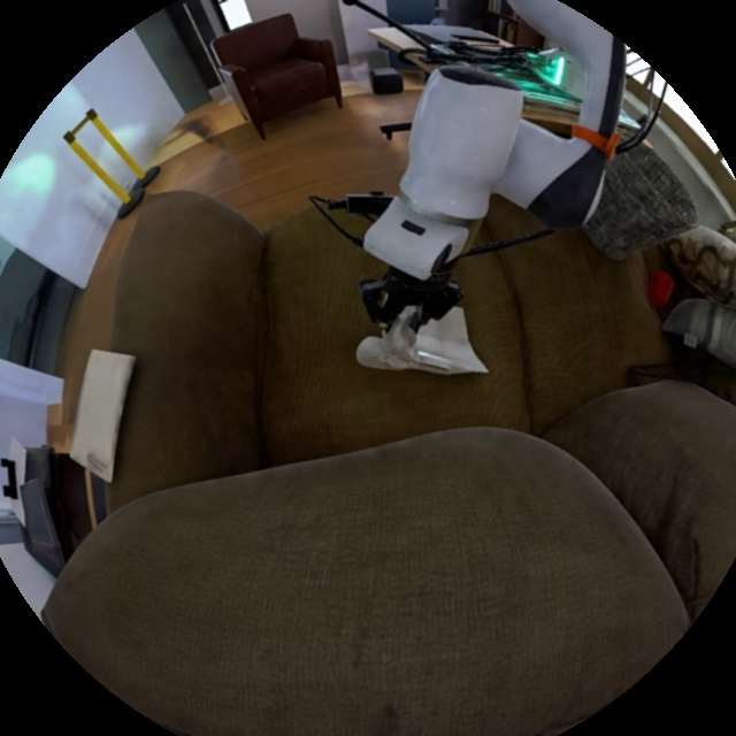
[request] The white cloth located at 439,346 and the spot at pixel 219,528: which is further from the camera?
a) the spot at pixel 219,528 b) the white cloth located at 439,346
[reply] b
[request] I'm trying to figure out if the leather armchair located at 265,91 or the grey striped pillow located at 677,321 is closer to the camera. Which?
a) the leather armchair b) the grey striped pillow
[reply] b
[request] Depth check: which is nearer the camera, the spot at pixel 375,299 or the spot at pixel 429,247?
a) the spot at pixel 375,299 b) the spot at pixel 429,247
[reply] b
